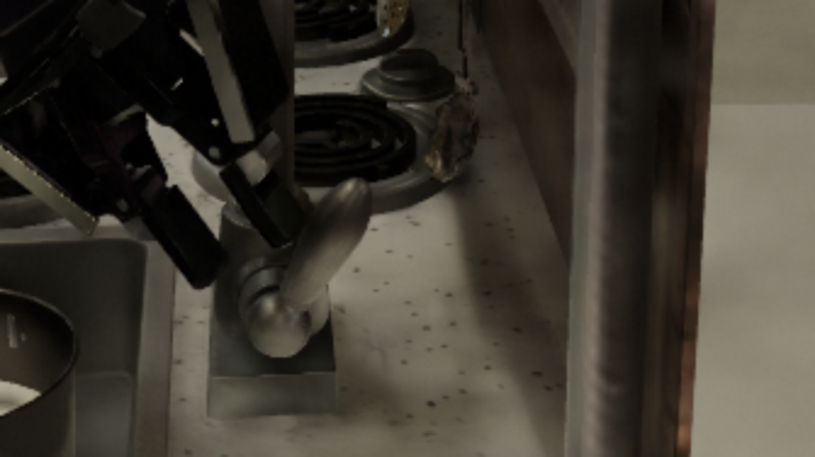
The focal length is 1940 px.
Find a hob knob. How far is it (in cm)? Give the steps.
Location: (407, 59)
Endpoints: (377, 68), (439, 68)
Size in pixels = 439 - 377 = 62 px
True size ≈ 3.5 cm
Distance from the camera = focal length · true size / size in pixels = 1940 · 3.5 / 62 = 109.5 cm
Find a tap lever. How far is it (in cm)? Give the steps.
Location: (332, 239)
Endpoints: (257, 347), (347, 179)
Size in pixels = √((347 - 257)² + (347 - 179)²) = 191 px
True size ≈ 7.4 cm
Distance from the camera = focal length · true size / size in pixels = 1940 · 7.4 / 191 = 75.2 cm
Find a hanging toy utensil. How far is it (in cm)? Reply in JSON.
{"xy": [456, 122], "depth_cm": 82.7}
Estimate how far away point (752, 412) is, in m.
1.82
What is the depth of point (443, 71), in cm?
108.5
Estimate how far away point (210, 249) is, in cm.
75.1
